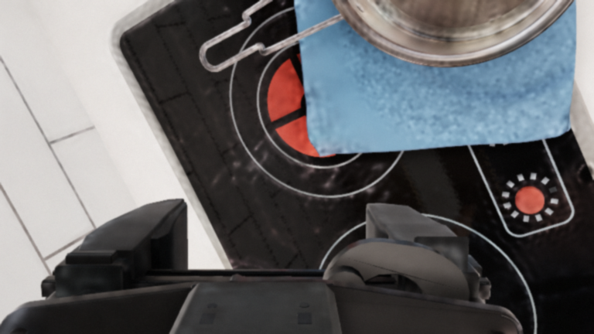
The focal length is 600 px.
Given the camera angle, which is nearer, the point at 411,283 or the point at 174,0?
the point at 411,283

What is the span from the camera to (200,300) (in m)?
0.107

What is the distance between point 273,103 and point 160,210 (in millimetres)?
137

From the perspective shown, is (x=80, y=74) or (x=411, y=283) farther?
(x=80, y=74)

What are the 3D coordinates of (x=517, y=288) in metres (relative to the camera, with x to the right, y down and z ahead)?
(0.100, 0.055, 0.274)

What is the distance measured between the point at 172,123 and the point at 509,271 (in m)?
0.180

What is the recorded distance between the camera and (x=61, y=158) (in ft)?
1.023

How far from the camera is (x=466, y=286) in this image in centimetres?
12.5

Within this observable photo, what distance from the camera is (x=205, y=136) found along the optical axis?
0.310 m

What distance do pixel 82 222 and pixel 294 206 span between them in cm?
10.9

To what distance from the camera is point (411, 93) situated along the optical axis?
0.847 feet

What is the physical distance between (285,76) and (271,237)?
0.085 m

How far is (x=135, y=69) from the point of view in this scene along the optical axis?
0.313m

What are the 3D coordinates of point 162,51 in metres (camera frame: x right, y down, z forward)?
(-0.068, -0.058, 0.304)

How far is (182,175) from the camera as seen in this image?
0.322m

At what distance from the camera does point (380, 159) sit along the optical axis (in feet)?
0.917

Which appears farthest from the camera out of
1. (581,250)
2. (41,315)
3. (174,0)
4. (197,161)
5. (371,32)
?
(197,161)
